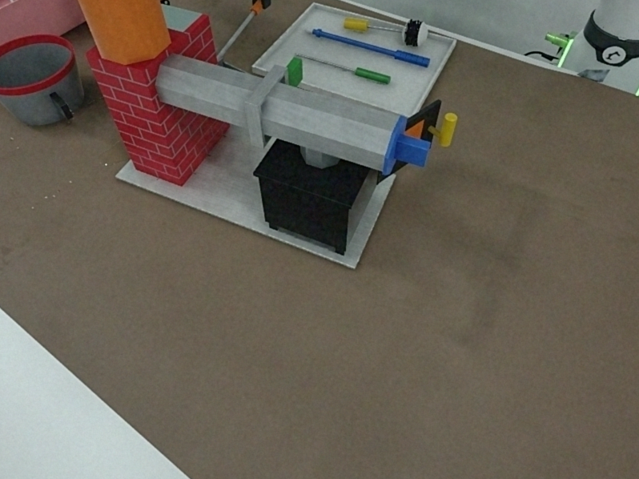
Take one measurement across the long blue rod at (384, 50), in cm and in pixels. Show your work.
Actual span ≈ 24.1 cm
Edge pixels: (304, 28), (429, 63)
Span in pixels = √((429 - 304)² + (63 - 28)²) = 130 px
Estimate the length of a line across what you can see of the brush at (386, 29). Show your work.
Actual span ≈ 15.8 cm
Edge pixels: (343, 25), (427, 34)
Span in pixels = √((427 - 343)² + (34 - 25)²) = 84 px
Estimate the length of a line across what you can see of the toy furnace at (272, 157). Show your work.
Actual span ≈ 39.9 cm
Edge pixels: (92, 37), (374, 225)
Span in pixels = √((374 - 92)² + (225 - 37)²) = 339 px
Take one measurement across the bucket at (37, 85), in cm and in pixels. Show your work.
Actual span ≈ 15.1 cm
Edge pixels: (19, 37), (40, 124)
Span in pixels = √((40 - 19)² + (124 - 37)²) = 89 px
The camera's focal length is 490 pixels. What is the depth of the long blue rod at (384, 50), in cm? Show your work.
Depth = focal length × actual span / span in pixels = 490 × 24.1 / 130 = 90.8 cm
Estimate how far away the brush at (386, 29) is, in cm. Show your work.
Depth = focal length × actual span / span in pixels = 490 × 15.8 / 84 = 92.2 cm
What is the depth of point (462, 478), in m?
0.45
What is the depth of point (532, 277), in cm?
58.1
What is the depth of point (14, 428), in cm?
48.5
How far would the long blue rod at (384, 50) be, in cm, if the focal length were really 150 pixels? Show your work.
Depth = focal length × actual span / span in pixels = 150 × 24.1 / 130 = 27.8 cm
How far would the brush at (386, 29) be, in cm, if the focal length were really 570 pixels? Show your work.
Depth = focal length × actual span / span in pixels = 570 × 15.8 / 84 = 107.2 cm
